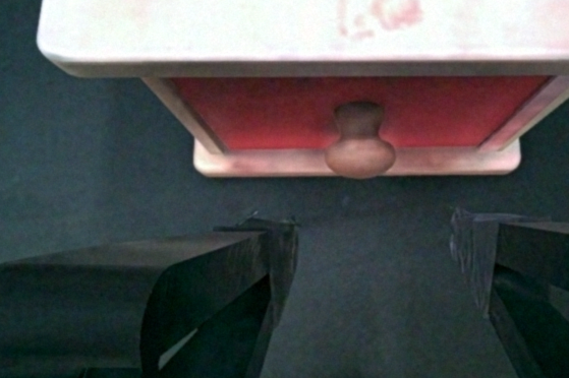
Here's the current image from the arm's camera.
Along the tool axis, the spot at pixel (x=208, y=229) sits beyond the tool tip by 6 centimetres.
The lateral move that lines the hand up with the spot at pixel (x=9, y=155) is 17 centimetres to the left.
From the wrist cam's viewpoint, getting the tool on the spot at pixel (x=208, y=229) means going down.
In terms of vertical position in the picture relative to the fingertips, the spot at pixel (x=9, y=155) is further up.
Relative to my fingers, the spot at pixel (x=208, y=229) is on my left.
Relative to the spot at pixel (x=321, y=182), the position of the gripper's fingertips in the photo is lower.
